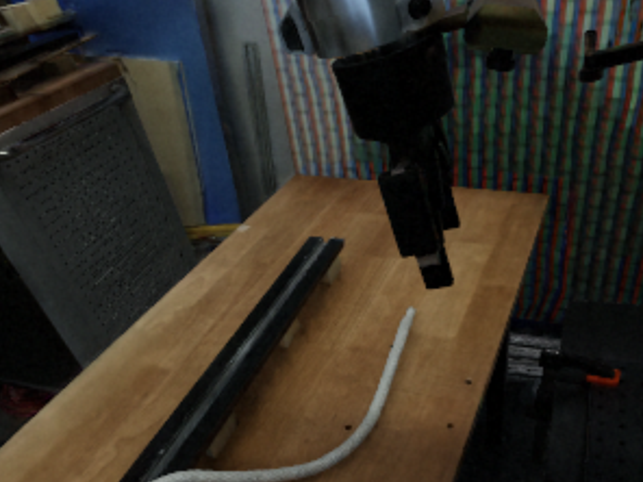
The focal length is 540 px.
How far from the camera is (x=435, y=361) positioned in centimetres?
74.8

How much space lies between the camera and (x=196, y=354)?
2.817ft

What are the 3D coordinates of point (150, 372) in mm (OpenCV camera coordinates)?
(-255, 205, 842)

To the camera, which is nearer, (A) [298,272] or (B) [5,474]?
(B) [5,474]

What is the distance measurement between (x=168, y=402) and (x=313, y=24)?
1.942 ft

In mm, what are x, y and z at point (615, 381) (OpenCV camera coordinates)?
(375, 177, 627)

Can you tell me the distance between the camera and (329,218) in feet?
3.83

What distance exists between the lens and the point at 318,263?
0.91 metres

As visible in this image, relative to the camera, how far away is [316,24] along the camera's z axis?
35.7 centimetres

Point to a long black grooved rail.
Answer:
(305, 272)

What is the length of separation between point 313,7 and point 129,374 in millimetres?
667

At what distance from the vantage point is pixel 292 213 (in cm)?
121.0

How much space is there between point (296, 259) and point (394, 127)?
0.58 metres

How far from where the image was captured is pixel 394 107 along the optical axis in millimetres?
363

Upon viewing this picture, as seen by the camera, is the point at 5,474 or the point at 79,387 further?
the point at 79,387

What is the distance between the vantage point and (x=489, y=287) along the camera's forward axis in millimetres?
872

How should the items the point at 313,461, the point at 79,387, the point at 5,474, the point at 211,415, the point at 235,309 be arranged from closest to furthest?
the point at 313,461 → the point at 211,415 → the point at 5,474 → the point at 79,387 → the point at 235,309

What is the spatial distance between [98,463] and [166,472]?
0.15 m
